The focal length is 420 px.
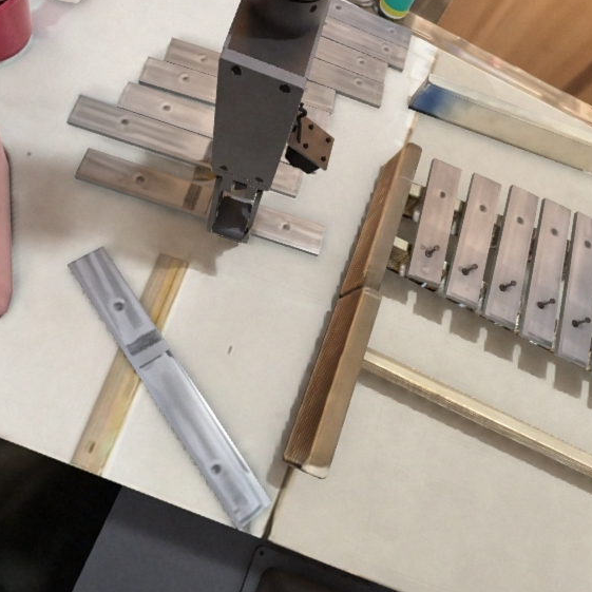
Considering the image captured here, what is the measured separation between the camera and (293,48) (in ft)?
0.636

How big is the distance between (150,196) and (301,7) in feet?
0.816

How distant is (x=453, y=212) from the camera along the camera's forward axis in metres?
0.408

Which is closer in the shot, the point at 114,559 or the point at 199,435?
the point at 199,435

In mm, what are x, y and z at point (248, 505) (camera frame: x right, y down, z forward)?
(-38, 168, 335)

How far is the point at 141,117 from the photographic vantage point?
409 mm

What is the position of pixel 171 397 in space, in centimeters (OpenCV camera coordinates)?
(-10.3, 8.3, 34.4)

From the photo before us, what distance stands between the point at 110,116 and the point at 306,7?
288 millimetres

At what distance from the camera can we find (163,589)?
527 mm

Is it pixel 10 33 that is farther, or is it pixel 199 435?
pixel 10 33

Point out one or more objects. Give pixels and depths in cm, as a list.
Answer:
- loose silver bar (130,184): 38.7 cm

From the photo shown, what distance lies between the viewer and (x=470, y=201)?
41.7cm

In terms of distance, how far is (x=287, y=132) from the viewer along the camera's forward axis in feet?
0.716

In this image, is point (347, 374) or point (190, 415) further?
point (190, 415)

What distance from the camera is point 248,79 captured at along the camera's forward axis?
19.1 cm

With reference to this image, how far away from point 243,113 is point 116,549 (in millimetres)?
557

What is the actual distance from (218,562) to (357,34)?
27.10 inches

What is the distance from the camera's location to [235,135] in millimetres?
230
